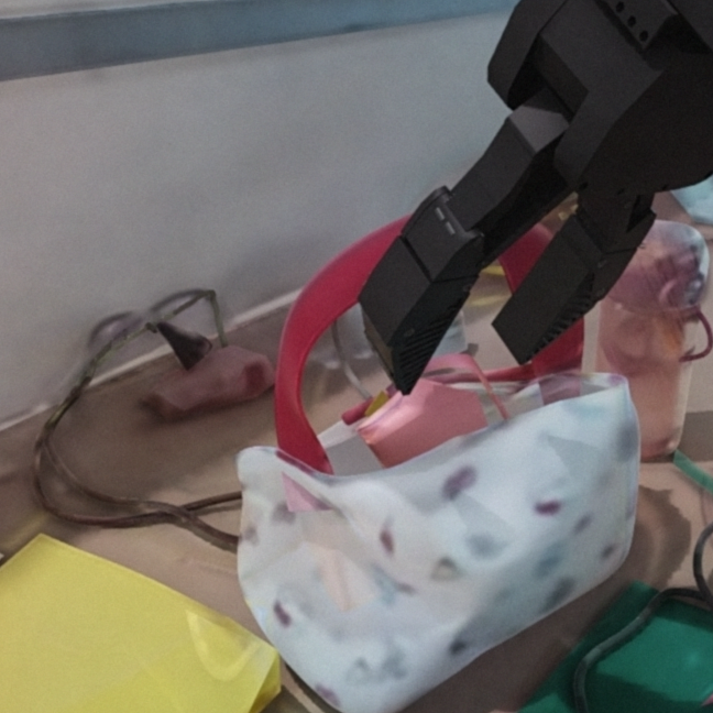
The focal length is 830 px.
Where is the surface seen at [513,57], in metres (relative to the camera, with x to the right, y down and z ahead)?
(0.051, -0.095, 0.270)

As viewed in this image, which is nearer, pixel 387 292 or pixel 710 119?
pixel 710 119

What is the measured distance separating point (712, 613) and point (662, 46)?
1.090 ft

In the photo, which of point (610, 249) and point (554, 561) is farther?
point (554, 561)

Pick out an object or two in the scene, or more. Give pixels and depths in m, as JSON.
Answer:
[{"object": "white basket", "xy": [445, 577], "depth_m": 0.370}]

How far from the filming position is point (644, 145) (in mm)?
260

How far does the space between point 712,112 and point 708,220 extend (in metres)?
0.876

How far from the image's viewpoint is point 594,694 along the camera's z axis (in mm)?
399

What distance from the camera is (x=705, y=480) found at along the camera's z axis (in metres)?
0.555

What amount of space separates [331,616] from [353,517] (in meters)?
0.057

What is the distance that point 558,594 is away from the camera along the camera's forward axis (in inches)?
16.61

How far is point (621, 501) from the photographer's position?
17.93 inches

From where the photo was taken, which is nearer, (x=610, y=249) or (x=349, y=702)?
(x=610, y=249)

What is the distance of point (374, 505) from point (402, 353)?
8.8cm

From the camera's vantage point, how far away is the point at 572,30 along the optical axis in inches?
9.94

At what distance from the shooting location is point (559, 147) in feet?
0.855

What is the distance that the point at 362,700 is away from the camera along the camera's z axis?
1.238 feet

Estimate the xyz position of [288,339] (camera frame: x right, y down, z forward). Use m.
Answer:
(-0.030, -0.007, 0.384)
